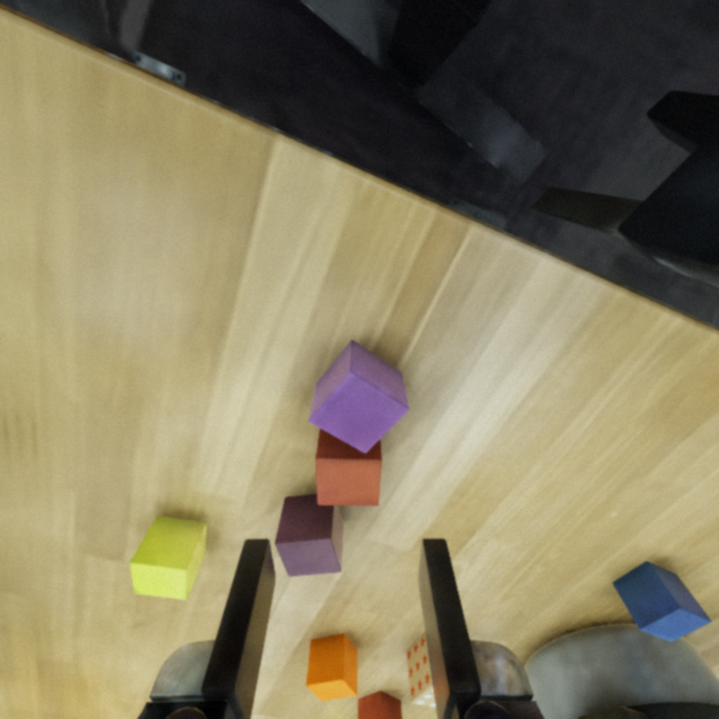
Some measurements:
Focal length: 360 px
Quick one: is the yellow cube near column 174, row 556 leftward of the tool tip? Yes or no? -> yes
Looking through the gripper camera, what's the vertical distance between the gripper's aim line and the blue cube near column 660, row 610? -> down: 9.7 cm
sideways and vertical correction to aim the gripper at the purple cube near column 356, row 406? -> right: 0.3 cm / up: 3.7 cm
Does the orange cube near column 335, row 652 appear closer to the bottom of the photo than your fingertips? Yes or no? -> yes
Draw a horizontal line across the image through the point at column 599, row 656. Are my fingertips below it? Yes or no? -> no
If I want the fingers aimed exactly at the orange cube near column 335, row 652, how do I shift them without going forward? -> left: 1.2 cm / down: 17.3 cm
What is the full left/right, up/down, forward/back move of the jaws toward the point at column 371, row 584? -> right: 1.1 cm / down: 11.4 cm / forward: 5.5 cm
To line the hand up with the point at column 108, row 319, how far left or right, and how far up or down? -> left: 8.9 cm / up: 5.8 cm
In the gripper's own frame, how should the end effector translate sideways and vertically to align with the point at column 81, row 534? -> left: 14.6 cm / down: 6.7 cm
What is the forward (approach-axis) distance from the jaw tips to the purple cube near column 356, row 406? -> 2.8 cm
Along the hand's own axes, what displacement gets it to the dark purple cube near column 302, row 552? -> left: 2.1 cm / down: 4.3 cm / forward: 2.8 cm
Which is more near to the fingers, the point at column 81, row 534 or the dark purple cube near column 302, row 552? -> the dark purple cube near column 302, row 552
